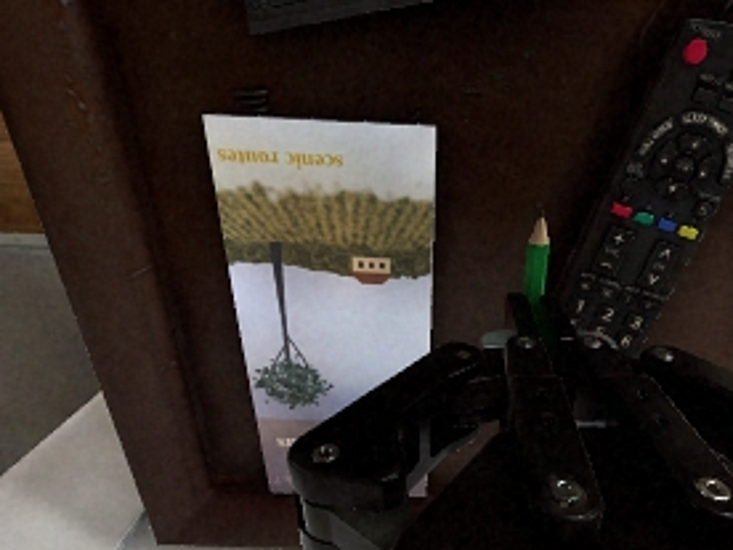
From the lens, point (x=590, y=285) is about 19 centimeters away.
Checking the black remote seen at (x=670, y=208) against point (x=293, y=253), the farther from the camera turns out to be point (x=293, y=253).
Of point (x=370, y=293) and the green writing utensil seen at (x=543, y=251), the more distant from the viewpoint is point (x=370, y=293).
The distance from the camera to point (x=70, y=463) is 42 centimeters.
